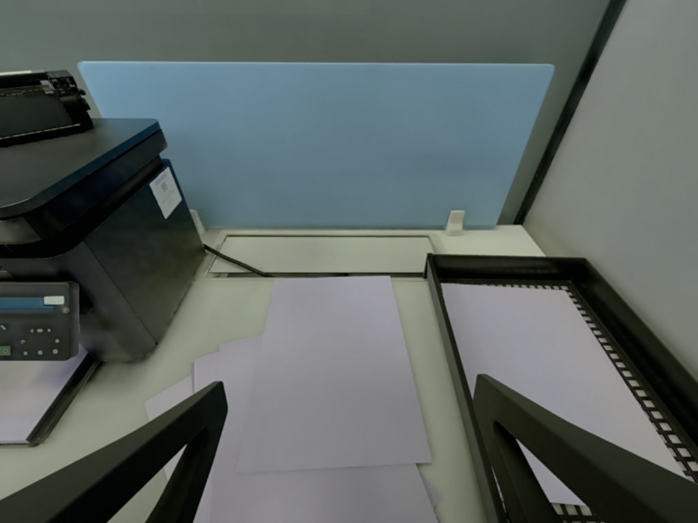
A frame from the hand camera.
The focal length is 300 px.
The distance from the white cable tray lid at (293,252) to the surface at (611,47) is 63.5 cm.
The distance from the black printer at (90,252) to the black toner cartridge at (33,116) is 20.3 cm.
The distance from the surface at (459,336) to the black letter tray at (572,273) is 26.2 cm.
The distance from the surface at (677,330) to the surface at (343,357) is 43.0 cm.
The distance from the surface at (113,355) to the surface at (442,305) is 45.7 cm.
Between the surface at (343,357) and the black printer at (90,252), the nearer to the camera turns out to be the black printer at (90,252).
